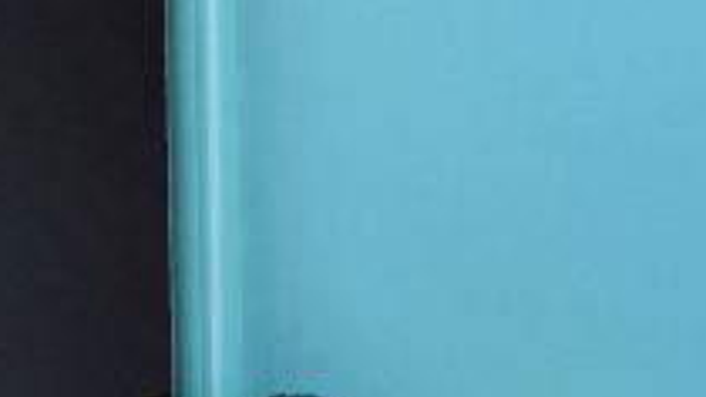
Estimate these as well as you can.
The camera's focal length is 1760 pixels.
Prompt: What's the camera depth reading for the spot at pixel x=569, y=38 (millimetres)? Number only.
Response: 128

Prompt: Which object, the spot at pixel x=203, y=173 or the spot at pixel x=569, y=297, has more distance to the camera?
Response: spot at pixel x=569, y=297

Prompt: How far into the scene is the spot at pixel x=196, y=5, counting from the camera (millimetres)? Number only.
Response: 97

Prompt: What's the distance to the spot at pixel x=364, y=328 from the camera position (millimetres)? Number only.
Response: 117

